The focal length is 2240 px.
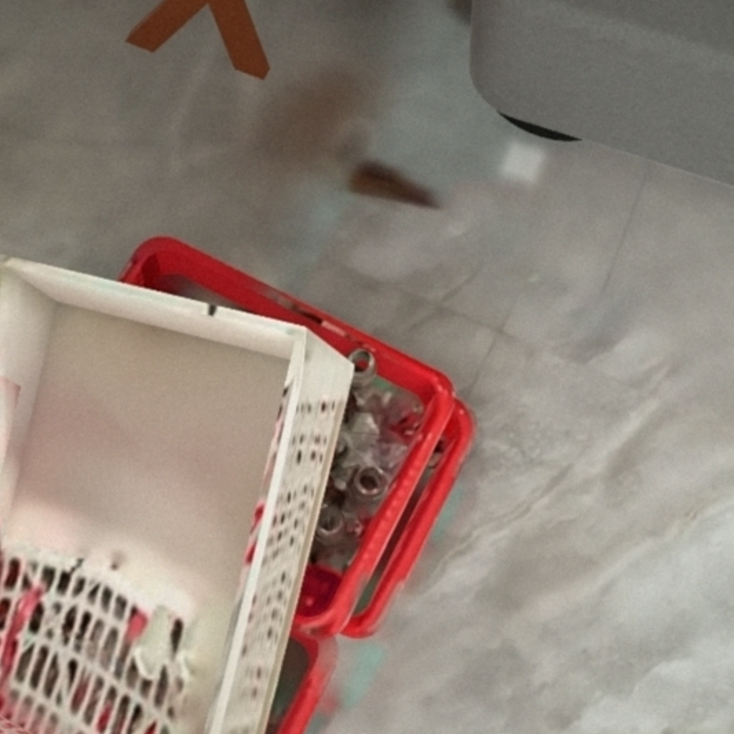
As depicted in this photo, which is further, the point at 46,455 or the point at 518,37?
the point at 518,37

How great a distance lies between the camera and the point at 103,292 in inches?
74.29

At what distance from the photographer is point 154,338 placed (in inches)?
78.17

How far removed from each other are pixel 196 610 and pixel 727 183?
696 millimetres

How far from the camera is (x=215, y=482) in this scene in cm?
194.4

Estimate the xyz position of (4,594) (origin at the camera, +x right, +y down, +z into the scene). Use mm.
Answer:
(-317, 199, 1960)

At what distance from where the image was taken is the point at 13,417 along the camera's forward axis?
6.467 feet

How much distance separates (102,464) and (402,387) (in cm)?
28.7

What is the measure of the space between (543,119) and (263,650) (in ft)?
2.153

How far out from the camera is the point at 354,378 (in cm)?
204.0

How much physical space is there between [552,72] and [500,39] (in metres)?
0.060

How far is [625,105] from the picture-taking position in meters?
2.154

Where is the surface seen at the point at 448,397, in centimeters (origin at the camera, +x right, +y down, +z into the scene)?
(7.3, 2.7, 202.1)

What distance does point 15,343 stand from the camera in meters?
1.951

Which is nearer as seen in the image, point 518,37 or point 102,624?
point 102,624

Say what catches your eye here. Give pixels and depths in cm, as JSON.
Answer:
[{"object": "white plastic basket", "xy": [174, 515], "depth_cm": 194.5}]

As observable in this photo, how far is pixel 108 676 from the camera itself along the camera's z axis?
1936mm
